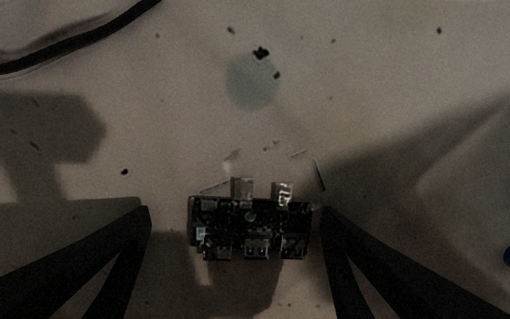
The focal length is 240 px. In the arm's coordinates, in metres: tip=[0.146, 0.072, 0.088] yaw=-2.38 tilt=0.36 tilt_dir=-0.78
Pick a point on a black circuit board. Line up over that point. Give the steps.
Black circuit board: pixel (235, 214)
Spot straight below the gripper: (237, 208)
Offset right in the picture ≈ -0.001 m
Offset up in the picture ≈ -0.003 m
Picture right, in the arm's axes = (cos(yaw), sin(yaw)) = (cos(-2.38), sin(-2.38)) = (-0.724, -0.690)
Picture up, in the arm's axes = (-sin(yaw), cos(yaw)) = (0.690, -0.724)
Move = offset right × picture right + offset up × picture up = -0.001 × (-0.724, -0.690) + (-0.003) × (0.690, -0.724) = (-0.001, 0.003) m
New position = tip + move = (0.146, 0.072) + (-0.001, 0.003) = (0.145, 0.075) m
Length of the move = √((-0.001)² + 0.003²) = 0.003 m
Lined up already (within 0.02 m)? 0.003 < 0.02, so yes
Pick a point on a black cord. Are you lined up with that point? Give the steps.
Black cord: pixel (70, 44)
Spot straight below the gripper: (237, 208)
Offset right in the picture ≈ -0.076 m
Offset up in the picture ≈ 0.075 m
Picture right, in the arm's axes = (cos(yaw), sin(yaw)) = (cos(-2.38), sin(-2.38)) = (-0.724, -0.690)
Picture up, in the arm's axes = (-sin(yaw), cos(yaw)) = (0.690, -0.724)
Move = offset right × picture right + offset up × picture up = -0.076 × (-0.724, -0.690) + 0.075 × (0.690, -0.724) = (0.107, -0.002) m
New position = tip + move = (0.146, 0.072) + (0.107, -0.002) = (0.253, 0.070) m
Length of the move = √(0.107² + (-0.002)²) = 0.107 m
Lined up (within 0.02 m)? 0.107 ≥ 0.02, so no
